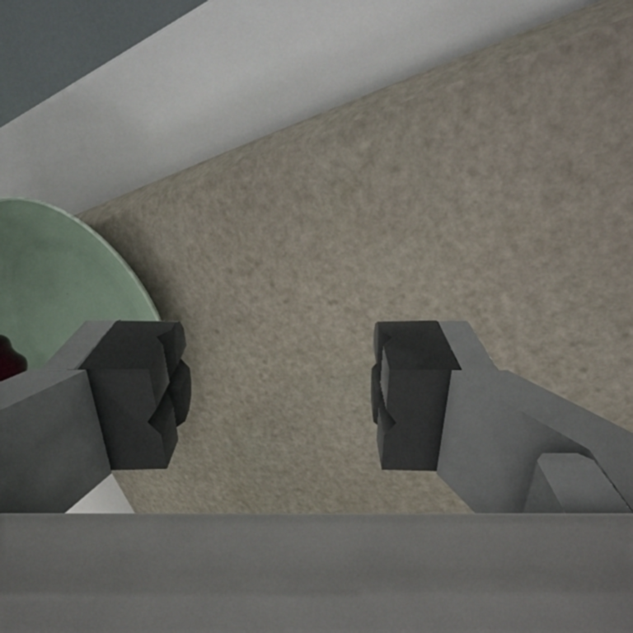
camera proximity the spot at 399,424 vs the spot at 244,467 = spot at 399,424
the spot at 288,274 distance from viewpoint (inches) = 10.0
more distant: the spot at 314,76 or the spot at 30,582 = spot at 314,76
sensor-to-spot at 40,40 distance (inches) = 45.4
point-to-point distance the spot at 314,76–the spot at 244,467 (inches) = 9.8
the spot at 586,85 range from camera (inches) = 6.9
